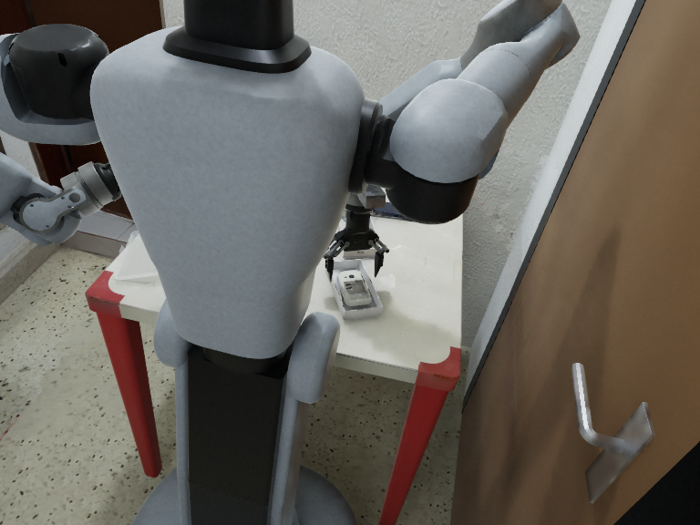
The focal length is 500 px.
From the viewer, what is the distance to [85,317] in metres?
1.959

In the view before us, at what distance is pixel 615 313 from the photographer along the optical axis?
2.356 feet

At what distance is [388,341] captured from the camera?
1024 mm

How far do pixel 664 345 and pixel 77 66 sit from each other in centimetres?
71.8

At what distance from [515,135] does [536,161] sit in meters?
0.110

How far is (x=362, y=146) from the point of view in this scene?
510 mm

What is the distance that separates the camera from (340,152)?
0.477 meters

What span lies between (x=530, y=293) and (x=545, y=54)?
2.391ft

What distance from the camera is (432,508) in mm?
1541

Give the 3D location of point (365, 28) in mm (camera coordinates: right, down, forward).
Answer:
(42, -659, 1414)

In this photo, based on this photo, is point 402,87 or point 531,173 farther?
point 531,173

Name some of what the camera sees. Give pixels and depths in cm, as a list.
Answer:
- white phone (357, 296): 108.8 cm

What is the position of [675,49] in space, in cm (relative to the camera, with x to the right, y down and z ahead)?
(48.6, -31.8, 74.9)

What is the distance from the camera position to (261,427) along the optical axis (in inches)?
31.46

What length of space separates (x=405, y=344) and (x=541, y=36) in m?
0.605

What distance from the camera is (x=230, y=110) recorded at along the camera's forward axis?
0.433 metres

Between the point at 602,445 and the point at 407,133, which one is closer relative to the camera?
the point at 407,133

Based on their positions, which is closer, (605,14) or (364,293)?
(364,293)
